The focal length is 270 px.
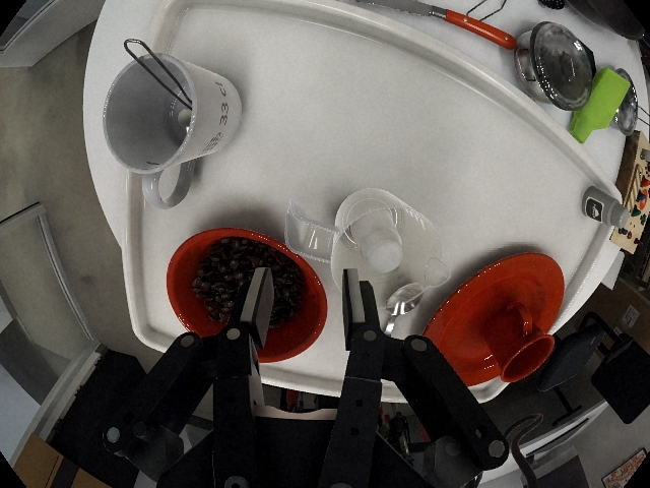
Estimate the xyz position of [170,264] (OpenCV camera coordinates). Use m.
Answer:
(-0.145, 0.019, 0.219)

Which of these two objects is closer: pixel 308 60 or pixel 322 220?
pixel 308 60

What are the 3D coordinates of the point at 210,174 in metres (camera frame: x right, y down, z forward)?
(-0.112, -0.068, 0.238)

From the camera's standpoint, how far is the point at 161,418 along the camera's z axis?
6.7 centimetres

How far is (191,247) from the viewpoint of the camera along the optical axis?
215mm

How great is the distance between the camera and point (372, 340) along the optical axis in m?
0.09

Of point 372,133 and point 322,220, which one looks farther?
point 322,220

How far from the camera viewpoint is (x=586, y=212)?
0.24m

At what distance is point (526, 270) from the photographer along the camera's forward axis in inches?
10.63

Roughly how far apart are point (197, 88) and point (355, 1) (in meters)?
0.17

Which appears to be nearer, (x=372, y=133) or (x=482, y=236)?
(x=372, y=133)

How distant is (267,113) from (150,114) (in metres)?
0.11

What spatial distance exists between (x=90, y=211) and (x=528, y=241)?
165.0 centimetres

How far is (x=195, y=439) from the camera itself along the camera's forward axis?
0.37 meters

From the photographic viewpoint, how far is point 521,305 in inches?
10.41

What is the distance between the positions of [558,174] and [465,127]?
0.509 feet

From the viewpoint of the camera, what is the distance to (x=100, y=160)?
0.23 m
